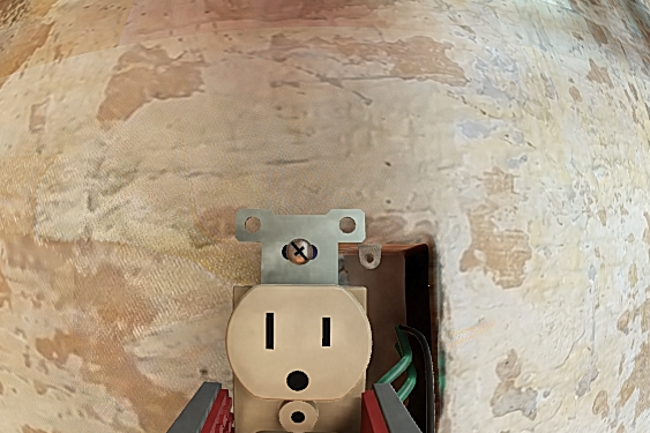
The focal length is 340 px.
how far the black wire at (420,335) from gripper fingers
a: 17.4 centimeters
b: 8.2 centimeters
c: 3.9 centimeters
d: 1.8 centimeters
b: 8.2 centimeters
